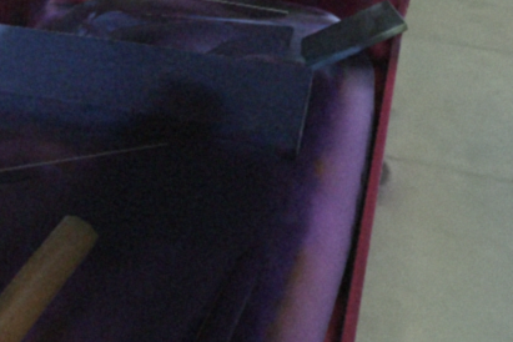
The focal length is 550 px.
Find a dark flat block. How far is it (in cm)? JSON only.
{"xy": [336, 34], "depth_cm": 43.7}
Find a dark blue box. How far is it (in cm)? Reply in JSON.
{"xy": [257, 119], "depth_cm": 35.8}
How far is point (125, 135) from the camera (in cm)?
38.2
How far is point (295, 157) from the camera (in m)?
0.362
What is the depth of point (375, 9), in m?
0.438
